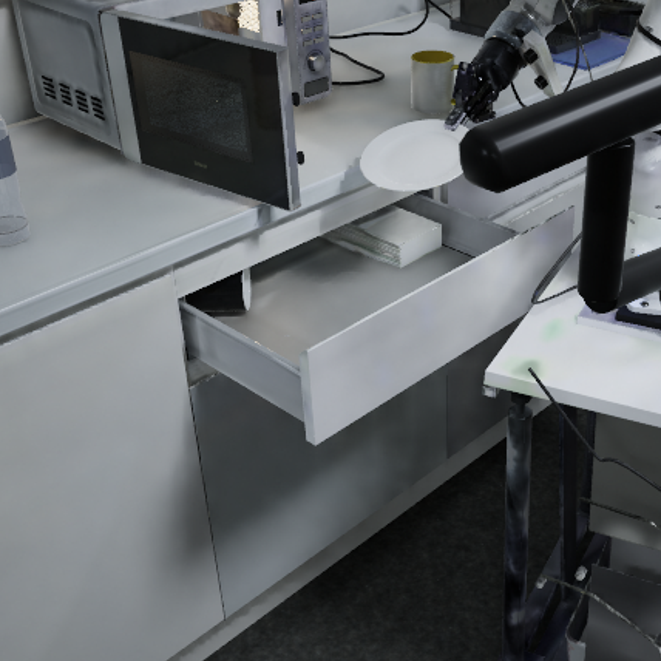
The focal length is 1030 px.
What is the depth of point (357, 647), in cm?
196.1
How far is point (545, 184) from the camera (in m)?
2.15
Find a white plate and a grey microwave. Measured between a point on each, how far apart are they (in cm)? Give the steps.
White plate: pixel (428, 158), depth ≈ 162.2 cm
Grey microwave: pixel (167, 40), depth ≈ 150.1 cm
Gap across the image ≈ 40.7 cm
Depth gap = 162.2 − 150.1 = 12.1 cm
Distance = √(gap across the image² + depth gap²) = √(40.7² + 12.1²) = 42.5 cm
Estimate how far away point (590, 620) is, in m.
1.58
